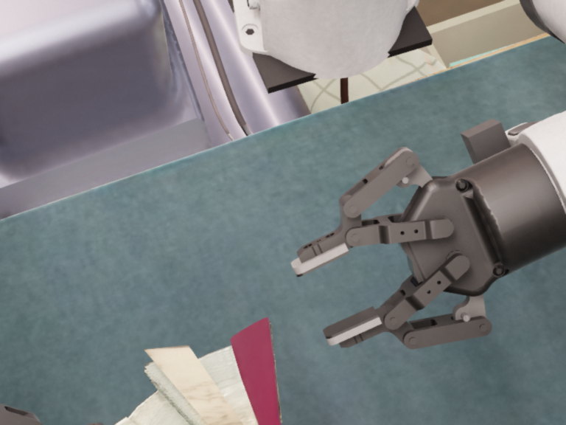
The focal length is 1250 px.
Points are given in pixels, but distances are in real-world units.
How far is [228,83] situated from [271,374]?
710mm

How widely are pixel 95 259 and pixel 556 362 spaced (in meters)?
0.41

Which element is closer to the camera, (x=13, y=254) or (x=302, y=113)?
(x=13, y=254)

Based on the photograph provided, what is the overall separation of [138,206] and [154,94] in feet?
0.75

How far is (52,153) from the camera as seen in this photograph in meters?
1.34

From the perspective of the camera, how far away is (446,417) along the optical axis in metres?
1.03

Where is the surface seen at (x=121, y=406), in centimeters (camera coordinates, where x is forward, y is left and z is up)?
(103.7, 13.3, -16.1)

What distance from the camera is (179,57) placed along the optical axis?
4.491 feet

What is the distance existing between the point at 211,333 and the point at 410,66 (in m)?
0.61

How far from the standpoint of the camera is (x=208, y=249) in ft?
3.65

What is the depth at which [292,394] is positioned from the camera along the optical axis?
1.04 metres

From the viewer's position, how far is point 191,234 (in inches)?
44.17

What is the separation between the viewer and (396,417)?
3.370 feet

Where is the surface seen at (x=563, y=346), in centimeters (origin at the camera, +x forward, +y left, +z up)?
(105.7, -23.7, -11.3)

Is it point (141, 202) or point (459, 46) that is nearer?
point (141, 202)

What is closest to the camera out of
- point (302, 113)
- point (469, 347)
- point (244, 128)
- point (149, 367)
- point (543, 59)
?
point (149, 367)

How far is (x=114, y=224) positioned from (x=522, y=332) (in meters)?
0.37

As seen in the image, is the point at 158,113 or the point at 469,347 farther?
the point at 158,113

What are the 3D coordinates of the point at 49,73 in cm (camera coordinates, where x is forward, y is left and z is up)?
(123.8, 23.1, 13.7)

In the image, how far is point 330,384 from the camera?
3.424 feet

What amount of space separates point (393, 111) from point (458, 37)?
68.2 cm

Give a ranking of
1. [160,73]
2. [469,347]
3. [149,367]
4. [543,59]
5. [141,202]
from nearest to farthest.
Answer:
1. [149,367]
2. [469,347]
3. [141,202]
4. [543,59]
5. [160,73]

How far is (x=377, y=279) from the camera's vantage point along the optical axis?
3.589ft
